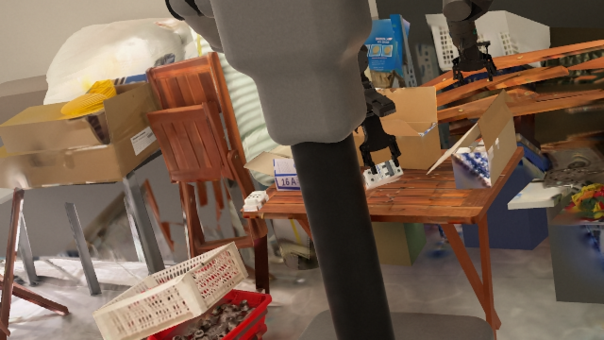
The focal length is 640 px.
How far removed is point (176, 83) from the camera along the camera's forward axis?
233.2cm

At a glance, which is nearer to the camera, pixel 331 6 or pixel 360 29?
pixel 331 6

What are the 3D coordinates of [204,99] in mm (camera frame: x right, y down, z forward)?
(-343, -247, 2266)

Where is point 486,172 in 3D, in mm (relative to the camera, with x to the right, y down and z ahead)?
(425, 5, 1484)

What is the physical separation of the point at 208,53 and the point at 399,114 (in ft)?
2.43

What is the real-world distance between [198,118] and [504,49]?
1.03 m

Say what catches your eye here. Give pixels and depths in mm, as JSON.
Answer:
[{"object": "long open cardboard box", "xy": [500, 122], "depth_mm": 1584}, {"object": "folded wooden chair", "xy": [187, 140], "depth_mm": 2272}, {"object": "small open cardboard box", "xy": [286, 178], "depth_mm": 1773}, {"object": "white plastic basket", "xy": [189, 298], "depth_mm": 1953}, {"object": "circuit breaker", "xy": [390, 175], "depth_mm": 1572}]

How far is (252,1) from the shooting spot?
1143mm

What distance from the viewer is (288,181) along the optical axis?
5.821ft

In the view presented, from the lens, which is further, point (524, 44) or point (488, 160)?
point (524, 44)

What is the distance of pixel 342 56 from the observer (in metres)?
1.15

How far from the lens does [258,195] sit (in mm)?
1733

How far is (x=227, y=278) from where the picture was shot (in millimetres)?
2096

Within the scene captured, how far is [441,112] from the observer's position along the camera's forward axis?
2.04 metres

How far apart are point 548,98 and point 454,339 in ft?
2.87

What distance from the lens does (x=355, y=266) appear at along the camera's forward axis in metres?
1.33

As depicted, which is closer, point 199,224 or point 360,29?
point 360,29

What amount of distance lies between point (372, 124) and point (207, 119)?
0.79m
